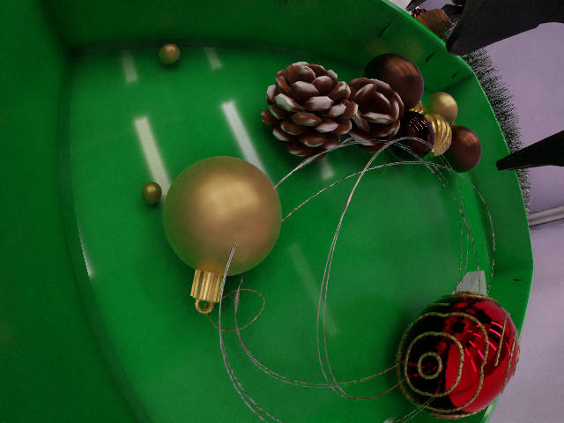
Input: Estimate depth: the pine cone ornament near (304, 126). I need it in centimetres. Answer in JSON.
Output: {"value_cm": 8.8}
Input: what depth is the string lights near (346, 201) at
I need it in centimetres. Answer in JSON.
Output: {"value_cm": 6.7}
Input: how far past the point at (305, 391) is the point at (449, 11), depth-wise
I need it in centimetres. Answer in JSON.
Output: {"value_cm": 18.9}
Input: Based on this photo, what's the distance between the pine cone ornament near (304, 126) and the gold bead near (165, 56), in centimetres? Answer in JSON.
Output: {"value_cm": 6.2}
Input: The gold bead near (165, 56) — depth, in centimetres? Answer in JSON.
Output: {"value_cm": 8.1}
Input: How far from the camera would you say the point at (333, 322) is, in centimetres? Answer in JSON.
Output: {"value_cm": 9.9}
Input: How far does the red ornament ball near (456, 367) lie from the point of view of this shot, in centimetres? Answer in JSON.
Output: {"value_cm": 7.0}
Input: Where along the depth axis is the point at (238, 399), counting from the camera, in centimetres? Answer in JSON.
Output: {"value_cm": 7.3}
